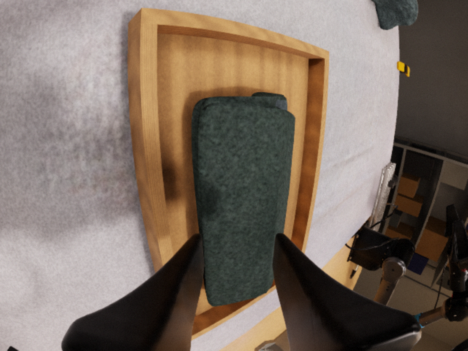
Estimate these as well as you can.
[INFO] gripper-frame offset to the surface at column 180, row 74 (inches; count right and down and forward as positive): (-1.3, -3.3, 1.7)
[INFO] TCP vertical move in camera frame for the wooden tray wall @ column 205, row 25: up
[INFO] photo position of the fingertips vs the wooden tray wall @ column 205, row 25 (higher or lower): lower
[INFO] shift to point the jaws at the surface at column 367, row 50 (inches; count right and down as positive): (7.9, -6.4)
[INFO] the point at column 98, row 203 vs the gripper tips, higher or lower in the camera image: higher
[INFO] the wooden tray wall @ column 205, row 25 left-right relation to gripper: left
